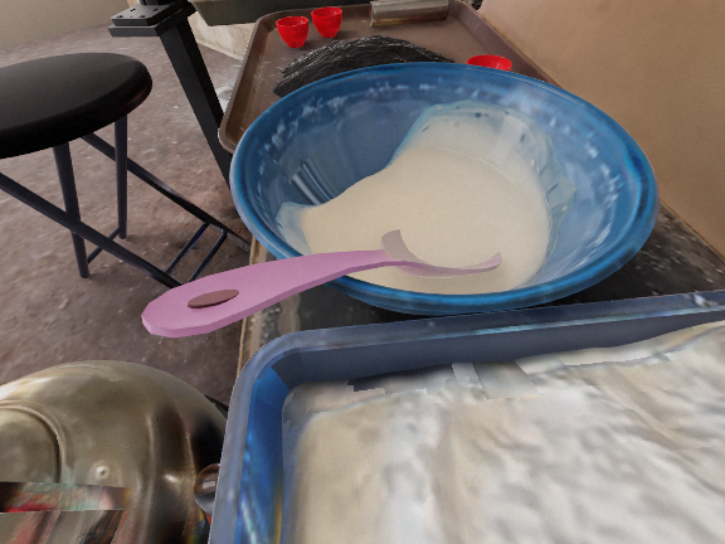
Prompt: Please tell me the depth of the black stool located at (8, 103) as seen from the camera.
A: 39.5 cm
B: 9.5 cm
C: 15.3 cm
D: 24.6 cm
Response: A

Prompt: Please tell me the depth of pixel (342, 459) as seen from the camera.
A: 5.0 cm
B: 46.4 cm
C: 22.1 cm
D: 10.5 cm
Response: D

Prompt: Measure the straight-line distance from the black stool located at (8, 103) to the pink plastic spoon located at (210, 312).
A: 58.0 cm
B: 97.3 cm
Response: A

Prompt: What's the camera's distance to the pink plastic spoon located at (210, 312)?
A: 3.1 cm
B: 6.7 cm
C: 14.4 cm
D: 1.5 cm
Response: B

